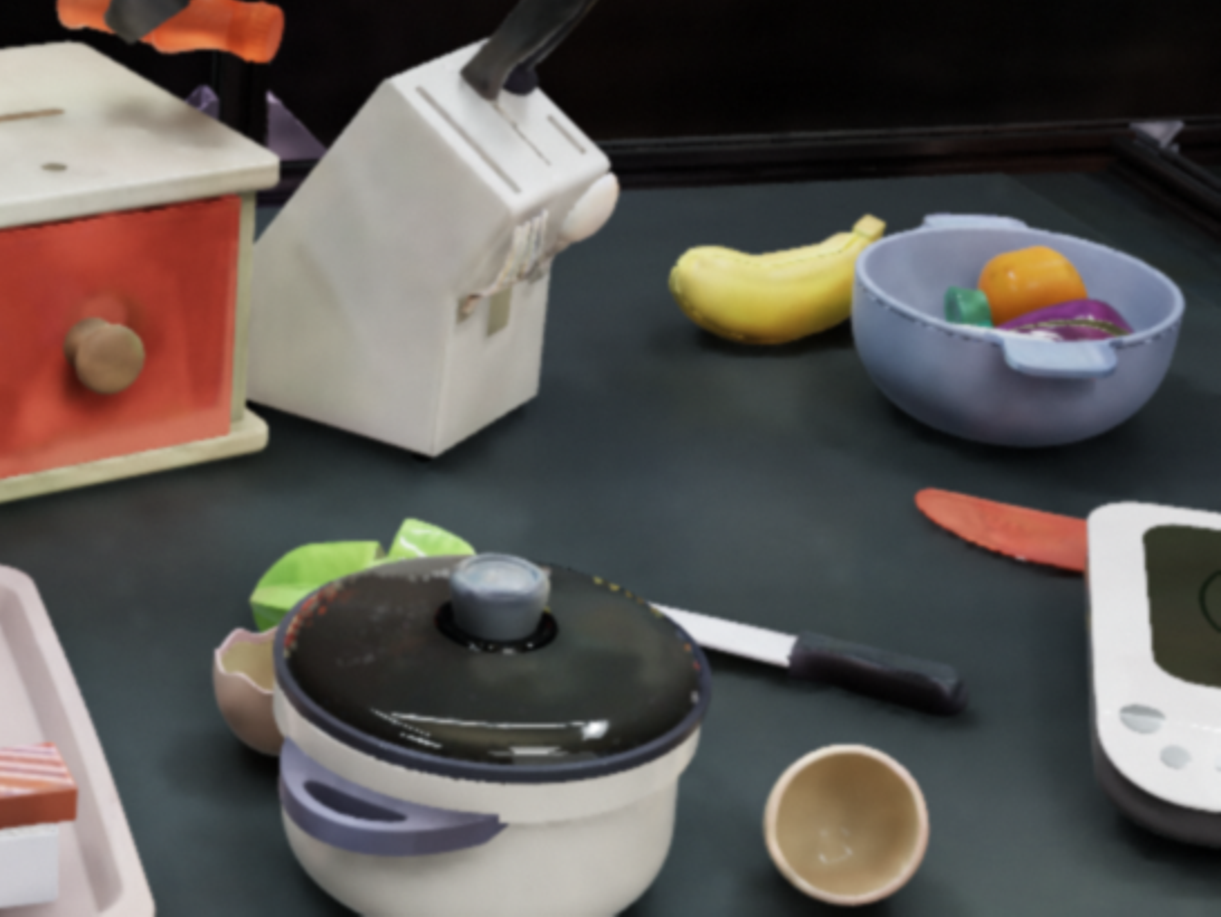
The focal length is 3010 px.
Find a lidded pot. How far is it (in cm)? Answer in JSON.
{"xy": [622, 826], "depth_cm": 77.8}
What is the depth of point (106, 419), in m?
1.022
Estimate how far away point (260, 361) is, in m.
1.088
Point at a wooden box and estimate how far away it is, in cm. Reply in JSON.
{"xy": [48, 235], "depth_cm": 98.2}
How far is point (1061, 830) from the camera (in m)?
0.862
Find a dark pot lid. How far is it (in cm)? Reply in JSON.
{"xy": [356, 669], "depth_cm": 77.8}
